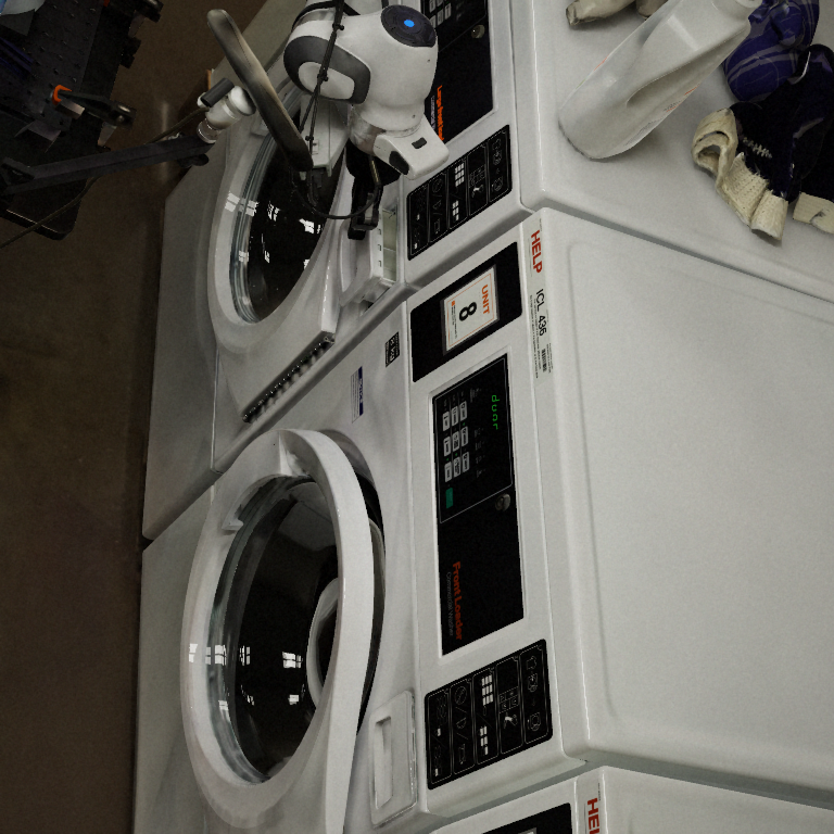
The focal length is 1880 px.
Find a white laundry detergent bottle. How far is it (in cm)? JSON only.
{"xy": [640, 71], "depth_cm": 219.6}
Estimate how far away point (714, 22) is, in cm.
217.9
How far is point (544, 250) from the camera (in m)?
2.21
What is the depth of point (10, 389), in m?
3.08
